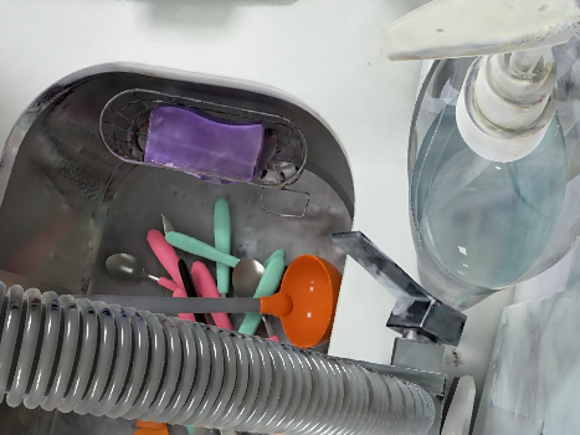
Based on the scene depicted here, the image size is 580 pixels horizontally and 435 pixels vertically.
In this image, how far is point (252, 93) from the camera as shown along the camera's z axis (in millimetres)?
684

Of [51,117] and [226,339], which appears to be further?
[51,117]

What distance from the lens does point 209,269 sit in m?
0.82

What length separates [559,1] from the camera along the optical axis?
22.7 cm

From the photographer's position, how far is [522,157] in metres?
0.32

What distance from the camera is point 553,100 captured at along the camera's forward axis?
300mm

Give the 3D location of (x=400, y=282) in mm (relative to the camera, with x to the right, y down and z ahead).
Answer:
(78, 46, 500)

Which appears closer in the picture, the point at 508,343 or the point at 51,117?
the point at 508,343

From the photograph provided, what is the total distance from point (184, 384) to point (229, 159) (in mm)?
587

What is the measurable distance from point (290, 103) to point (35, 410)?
41.8 cm

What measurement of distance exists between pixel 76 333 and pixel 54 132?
0.62 m

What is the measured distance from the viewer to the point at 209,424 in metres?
0.17

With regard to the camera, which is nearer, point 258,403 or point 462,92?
point 258,403

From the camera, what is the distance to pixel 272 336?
775mm

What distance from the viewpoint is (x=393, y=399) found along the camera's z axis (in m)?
0.22

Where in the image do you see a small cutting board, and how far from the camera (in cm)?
[559,341], 41.2 cm

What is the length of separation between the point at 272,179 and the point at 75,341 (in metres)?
0.61

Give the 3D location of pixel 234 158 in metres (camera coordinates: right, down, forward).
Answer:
(-0.053, -0.058, 0.737)
